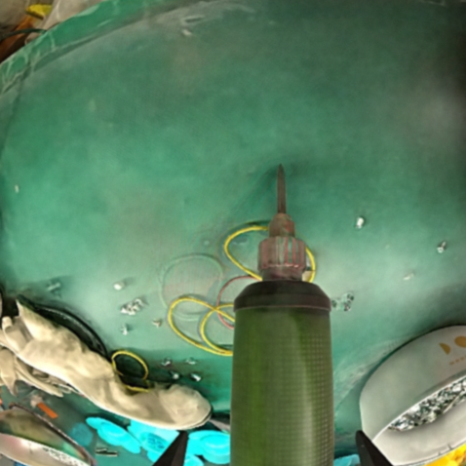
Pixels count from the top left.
Operator: If I wanted my jaws lined up with the beige rags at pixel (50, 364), how far would I slide sideways? (Unit: cm) No need to be exact.
Robot: left by 19
Operator: Is the spot at pixel (434, 42) within a radius of 39 centimeters around the gripper fingertips? Return a boolean.
Robot: True
Operator: Before grasping the spot at pixel (233, 315), should you move the gripper right? Return a boolean.
Robot: False
Operator: Give me the fingertip distance to the spot at pixel (79, 403). (Unit: cm) No need to be exact. Number only.
Robot: 29
Operator: How far away along the pointing direction is the beige rags from the gripper fingertips? (Unit: cm) No need to be exact. Number only.
Robot: 6
